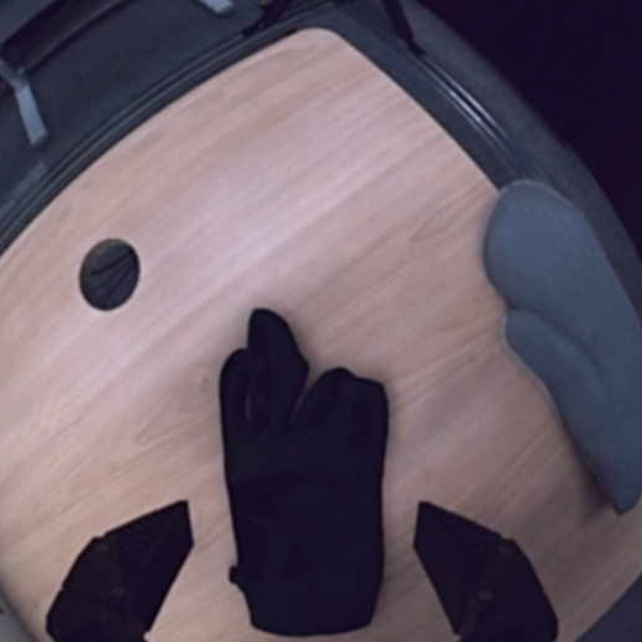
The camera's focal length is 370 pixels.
- How far away does the grey mitten located at (593, 316) sit from the point where this was shot? (in cm)
- 19.0 cm
- I'm wondering how far the grey mitten located at (593, 316) is from the point at (364, 453). (in cm)
- 16.6 cm
- What's the camera's distance to the point at (41, 619)? (in cm)
- 18.7 cm
- Give the depth of the point at (364, 453) relative to the camera. (in cm)
- 19.9 cm
- At what distance from the camera does the point at (616, 185) appear? (in cm)
- 85.7 cm
- For my depth test, please say which of the point at (12, 50) and the point at (353, 364) is the farther object.
- The point at (12, 50)
- Estimate the distance between the camera and the point at (425, 457). (in cm)
- 21.4 cm
